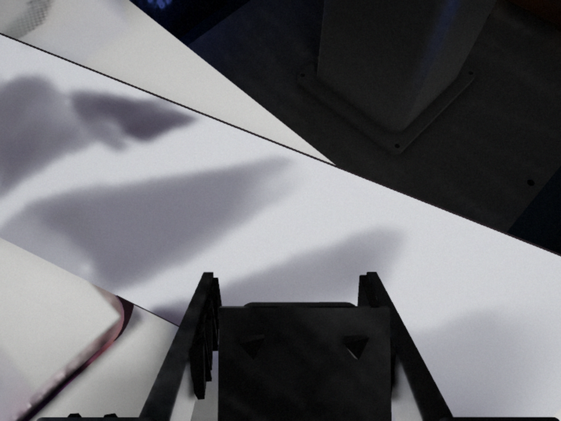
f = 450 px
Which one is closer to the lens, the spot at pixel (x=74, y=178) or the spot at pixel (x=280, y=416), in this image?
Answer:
the spot at pixel (x=280, y=416)
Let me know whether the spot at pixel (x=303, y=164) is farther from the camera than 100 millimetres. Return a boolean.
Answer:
true
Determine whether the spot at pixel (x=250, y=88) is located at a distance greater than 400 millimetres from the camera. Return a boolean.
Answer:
true
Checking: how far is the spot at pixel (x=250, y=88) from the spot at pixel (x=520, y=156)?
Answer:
380 millimetres
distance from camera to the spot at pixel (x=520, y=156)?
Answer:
594 millimetres
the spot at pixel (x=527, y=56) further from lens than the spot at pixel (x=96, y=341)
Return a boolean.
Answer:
true
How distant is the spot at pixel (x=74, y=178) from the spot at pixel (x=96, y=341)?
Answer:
77 millimetres
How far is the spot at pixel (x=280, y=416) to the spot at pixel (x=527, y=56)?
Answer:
747 millimetres
